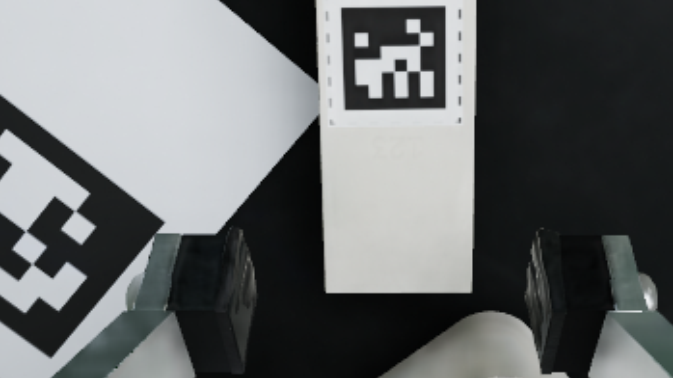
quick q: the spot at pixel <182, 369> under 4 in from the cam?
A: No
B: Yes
A: No
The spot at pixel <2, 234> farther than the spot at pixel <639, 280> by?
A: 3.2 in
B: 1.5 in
A: 3.2 in
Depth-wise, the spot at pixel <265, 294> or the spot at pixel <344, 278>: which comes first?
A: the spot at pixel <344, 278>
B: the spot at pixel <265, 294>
A: the spot at pixel <344, 278>
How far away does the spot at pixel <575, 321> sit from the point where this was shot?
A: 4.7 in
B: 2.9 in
A: 4.7 in
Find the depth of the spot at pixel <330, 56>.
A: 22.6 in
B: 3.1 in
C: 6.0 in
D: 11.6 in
C: 6.0 in
